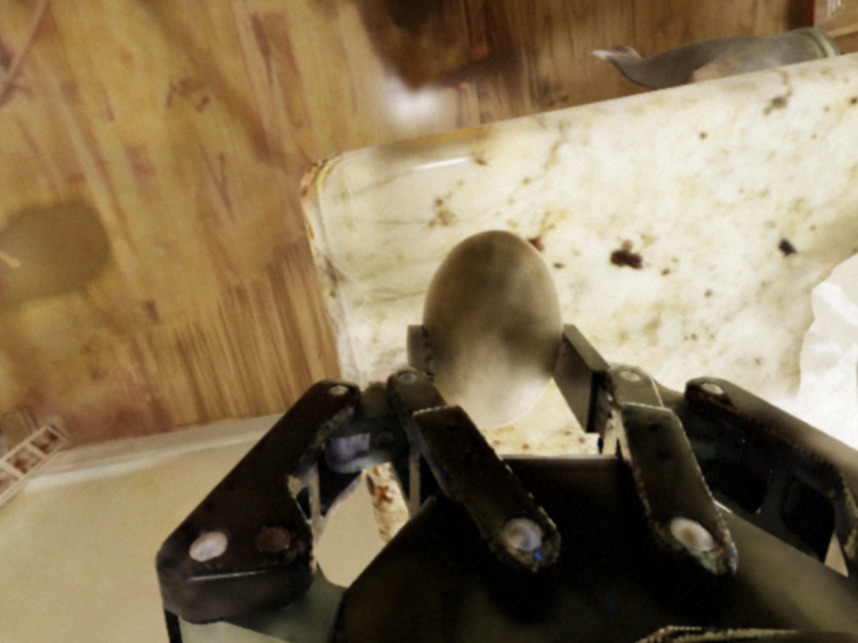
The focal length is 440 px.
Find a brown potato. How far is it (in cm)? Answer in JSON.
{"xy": [499, 338], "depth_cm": 13.6}
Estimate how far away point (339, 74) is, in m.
1.040
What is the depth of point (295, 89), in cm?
104.7
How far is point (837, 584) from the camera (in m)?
0.066
